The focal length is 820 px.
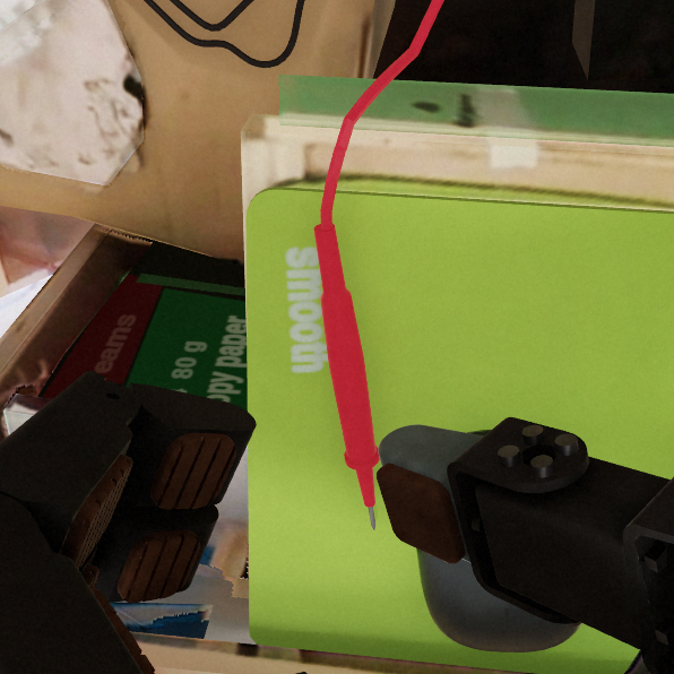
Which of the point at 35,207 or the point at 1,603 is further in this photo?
the point at 35,207

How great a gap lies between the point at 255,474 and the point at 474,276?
11.0cm

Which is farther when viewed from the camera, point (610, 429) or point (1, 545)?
point (610, 429)

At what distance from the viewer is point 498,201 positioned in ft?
0.73

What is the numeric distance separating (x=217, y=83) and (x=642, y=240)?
312 mm

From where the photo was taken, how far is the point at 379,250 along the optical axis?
9.17 inches

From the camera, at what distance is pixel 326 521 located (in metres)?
0.30

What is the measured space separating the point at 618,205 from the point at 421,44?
0.07 metres

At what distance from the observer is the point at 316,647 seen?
0.34 m

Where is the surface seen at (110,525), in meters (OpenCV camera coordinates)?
(-0.047, 0.039, 0.168)

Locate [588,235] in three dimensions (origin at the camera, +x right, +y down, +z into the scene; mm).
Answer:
(69, -28, 222)

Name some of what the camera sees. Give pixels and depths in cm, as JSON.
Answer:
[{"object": "red test probe", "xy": [348, 380], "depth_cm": 24.7}, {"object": "black usb cord", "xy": [155, 6], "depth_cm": 44.5}]

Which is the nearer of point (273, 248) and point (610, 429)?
point (273, 248)

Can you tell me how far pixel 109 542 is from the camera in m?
0.17

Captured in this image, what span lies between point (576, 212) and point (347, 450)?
0.341 ft

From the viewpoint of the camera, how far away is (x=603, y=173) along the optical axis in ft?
0.71

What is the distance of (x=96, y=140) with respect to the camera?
19.16 inches

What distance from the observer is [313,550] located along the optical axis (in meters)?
0.31
